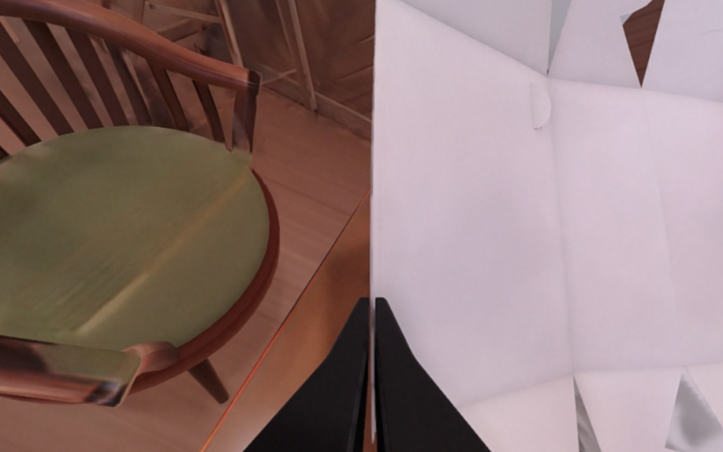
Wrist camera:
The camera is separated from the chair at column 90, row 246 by 57.9 centimetres.
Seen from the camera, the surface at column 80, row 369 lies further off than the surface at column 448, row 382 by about 22.1 centimetres.
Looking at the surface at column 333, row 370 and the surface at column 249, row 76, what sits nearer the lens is the surface at column 333, row 370.
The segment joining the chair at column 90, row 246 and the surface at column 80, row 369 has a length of 30.7 centimetres.
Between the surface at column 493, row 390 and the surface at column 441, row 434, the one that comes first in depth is the surface at column 441, row 434.
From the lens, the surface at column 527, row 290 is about 15.4 centimetres away.
